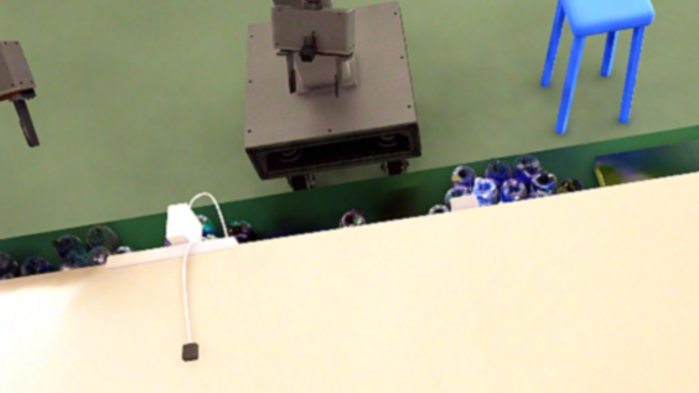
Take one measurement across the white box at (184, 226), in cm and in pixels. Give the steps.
Real size: about 5.1 cm
Endpoints: (184, 203), (184, 243)
Apparent size = 243 - 203 = 40 px
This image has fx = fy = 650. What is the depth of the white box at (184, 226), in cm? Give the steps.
Depth = focal length * real size / apparent size = 650 * 5.1 / 40 = 82.9 cm
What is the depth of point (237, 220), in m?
1.371
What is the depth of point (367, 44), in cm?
207.6
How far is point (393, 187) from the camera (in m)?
1.369
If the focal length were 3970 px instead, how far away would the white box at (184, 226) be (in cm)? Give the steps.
Depth = focal length * real size / apparent size = 3970 * 5.1 / 40 = 506.2 cm
